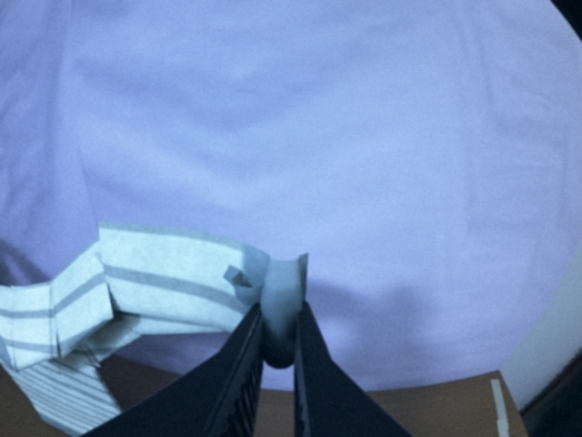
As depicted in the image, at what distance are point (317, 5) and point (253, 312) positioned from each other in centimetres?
24.6

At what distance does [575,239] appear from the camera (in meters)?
0.259

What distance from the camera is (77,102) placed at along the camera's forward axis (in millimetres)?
223

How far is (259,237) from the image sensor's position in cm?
28.6

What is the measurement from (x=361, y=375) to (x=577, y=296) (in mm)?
572

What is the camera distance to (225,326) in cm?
10.2

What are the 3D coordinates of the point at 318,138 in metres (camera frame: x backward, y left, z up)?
(-0.236, -0.026, 0.074)

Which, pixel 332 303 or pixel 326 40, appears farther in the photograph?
pixel 332 303

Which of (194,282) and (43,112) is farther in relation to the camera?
(43,112)

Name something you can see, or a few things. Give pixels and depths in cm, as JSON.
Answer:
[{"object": "sweatshirt", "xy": [139, 277], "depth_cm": 10.9}]

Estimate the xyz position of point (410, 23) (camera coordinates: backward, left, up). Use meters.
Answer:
(-0.179, -0.111, 0.181)

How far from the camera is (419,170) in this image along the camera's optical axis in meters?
0.242

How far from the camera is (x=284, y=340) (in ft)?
0.232

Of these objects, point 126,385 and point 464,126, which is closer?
point 464,126

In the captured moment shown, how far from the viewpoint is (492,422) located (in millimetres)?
300

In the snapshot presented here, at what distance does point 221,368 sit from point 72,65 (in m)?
0.368

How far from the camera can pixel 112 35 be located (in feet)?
0.623

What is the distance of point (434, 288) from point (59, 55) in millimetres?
581
